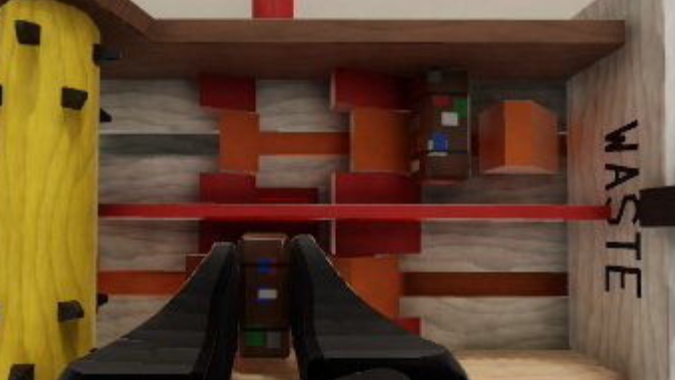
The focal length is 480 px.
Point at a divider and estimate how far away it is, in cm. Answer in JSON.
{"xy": [396, 215], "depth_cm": 14.0}
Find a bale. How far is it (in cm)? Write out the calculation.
Location: (444, 155)
Opposite edges: (439, 66), (439, 184)
Size in the image = 184 − 66 = 118 px
Physical size ≈ 3.7 cm
Depth = focal length × physical size ÷ size in the image = 480 × 3.7 ÷ 118 = 15.1 cm
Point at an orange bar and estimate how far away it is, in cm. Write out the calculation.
Location: (368, 139)
Opposite edges: (219, 139), (410, 139)
Size in the image = 410 − 219 = 191 px
Physical size ≈ 6.4 cm
Depth = focal length × physical size ÷ size in the image = 480 × 6.4 ÷ 191 = 16.1 cm
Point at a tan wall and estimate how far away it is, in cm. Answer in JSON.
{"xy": [532, 373], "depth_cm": 13.9}
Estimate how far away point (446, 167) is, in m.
0.150
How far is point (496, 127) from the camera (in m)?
0.153
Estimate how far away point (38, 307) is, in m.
0.105
